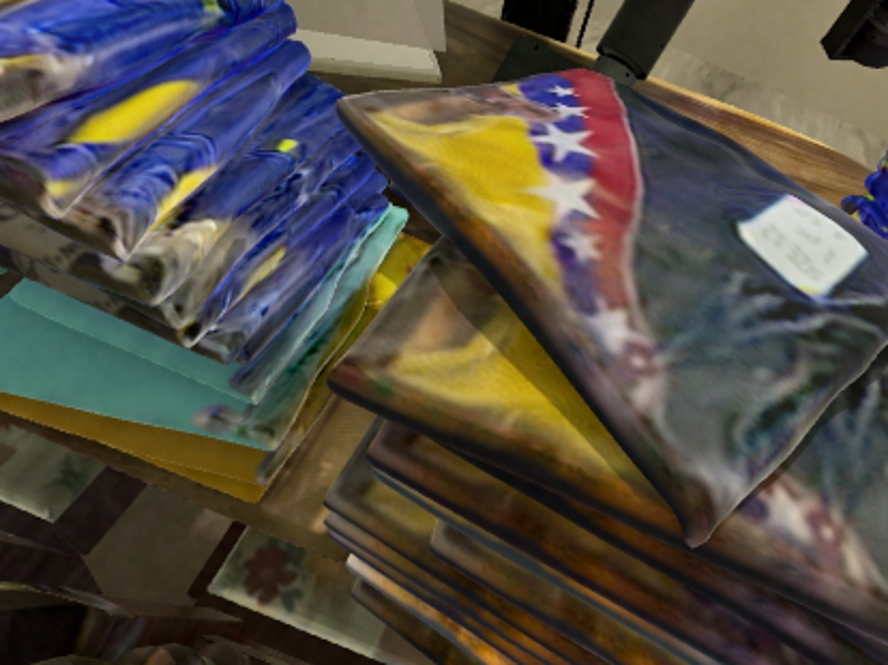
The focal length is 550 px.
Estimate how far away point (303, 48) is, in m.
0.318
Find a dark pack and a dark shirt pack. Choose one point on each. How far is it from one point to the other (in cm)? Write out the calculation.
Dark pack: at (878, 477), depth ≈ 18.4 cm
Dark shirt pack: at (723, 642), depth ≈ 18.0 cm
Difference across the image ≈ 7.5 cm
Depth difference = 18.4 − 18.0 = 0.4 cm
Total distance = √(difference across the image² + depth difference²) = √(7.5² + 0.4²) = 7.5 cm
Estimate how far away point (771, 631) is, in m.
0.178
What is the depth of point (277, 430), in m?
0.292
